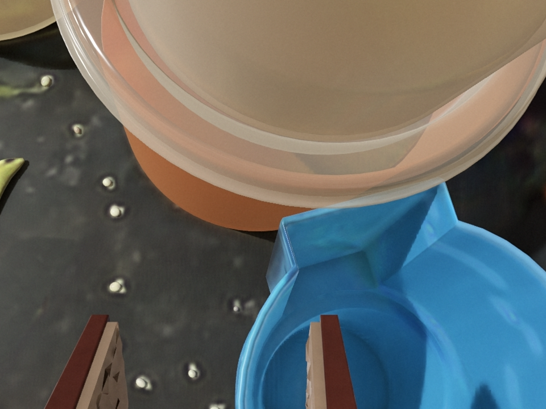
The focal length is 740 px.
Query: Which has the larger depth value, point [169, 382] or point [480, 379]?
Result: point [169, 382]
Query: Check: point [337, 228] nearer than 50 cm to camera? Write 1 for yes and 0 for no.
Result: 1
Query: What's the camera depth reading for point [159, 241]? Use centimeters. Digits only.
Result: 29.0
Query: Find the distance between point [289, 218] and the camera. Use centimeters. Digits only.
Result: 18.0
